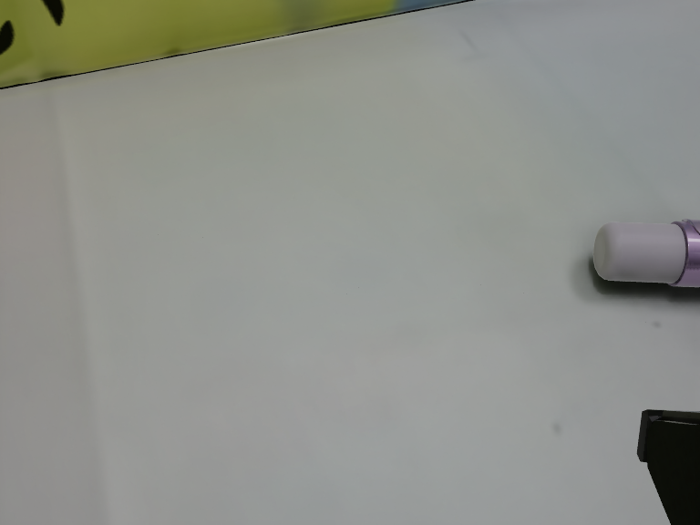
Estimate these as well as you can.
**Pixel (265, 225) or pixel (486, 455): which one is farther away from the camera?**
pixel (265, 225)

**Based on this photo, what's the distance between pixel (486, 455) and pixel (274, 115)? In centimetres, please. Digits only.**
21.0

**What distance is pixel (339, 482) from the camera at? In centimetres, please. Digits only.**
25.0

